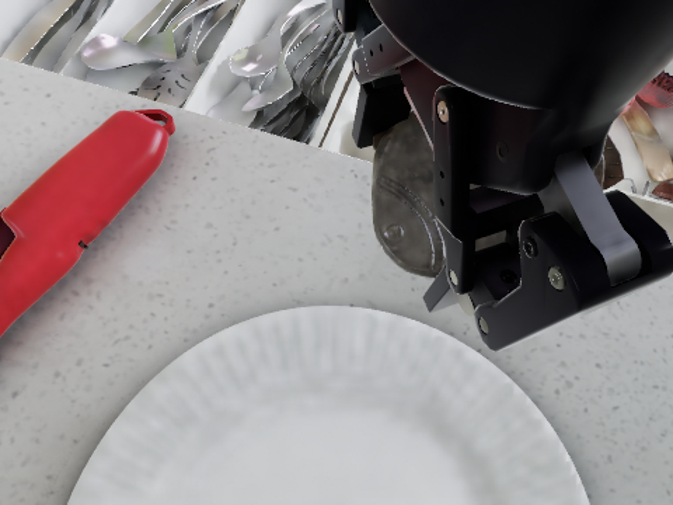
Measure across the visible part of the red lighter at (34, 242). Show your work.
Actual size ≈ 4.4 cm
Edges: (1, 212), (67, 273)
Apparent size = √((67 - 1)² + (273 - 212)²) = 90 px
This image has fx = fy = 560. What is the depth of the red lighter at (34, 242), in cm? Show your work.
Depth = focal length · actual size / apparent size = 560 · 4.4 / 90 = 27.4 cm
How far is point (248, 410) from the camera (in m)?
0.264
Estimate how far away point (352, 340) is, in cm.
27.5
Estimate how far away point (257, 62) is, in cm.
54.1
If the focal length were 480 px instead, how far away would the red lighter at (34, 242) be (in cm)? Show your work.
Depth = focal length · actual size / apparent size = 480 · 4.4 / 90 = 23.5 cm
